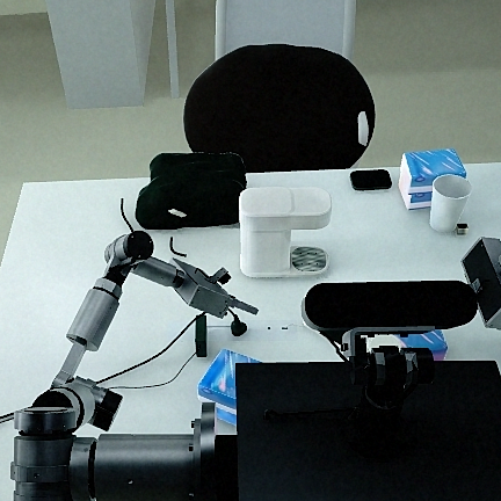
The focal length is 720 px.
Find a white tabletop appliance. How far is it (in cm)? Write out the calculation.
Position in the image: (270, 227)
Edges: (285, 187), (285, 277)
Size in pixels = 277 - 187 = 90 px
True size ≈ 21.9 cm
Depth = focal length * true size / size in pixels = 720 * 21.9 / 90 = 175.2 cm
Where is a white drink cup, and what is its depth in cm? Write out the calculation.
Position in the image: (458, 195)
Edges: (433, 229), (457, 175)
Size in pixels = sqrt((457 - 433)^2 + (229 - 175)^2) = 59 px
True size ≈ 14.1 cm
Depth = focal length * true size / size in pixels = 720 * 14.1 / 59 = 172.1 cm
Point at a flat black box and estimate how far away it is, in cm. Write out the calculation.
Position in the image: (361, 180)
Edges: (350, 181), (390, 179)
Size in pixels = sqrt((390 - 350)^2 + (181 - 179)^2) = 40 px
True size ≈ 10.5 cm
Depth = focal length * true size / size in pixels = 720 * 10.5 / 40 = 189.0 cm
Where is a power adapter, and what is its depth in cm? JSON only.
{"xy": [202, 351], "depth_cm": 156.4}
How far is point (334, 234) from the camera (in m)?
1.81
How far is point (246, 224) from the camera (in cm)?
160.8
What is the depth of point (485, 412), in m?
0.76
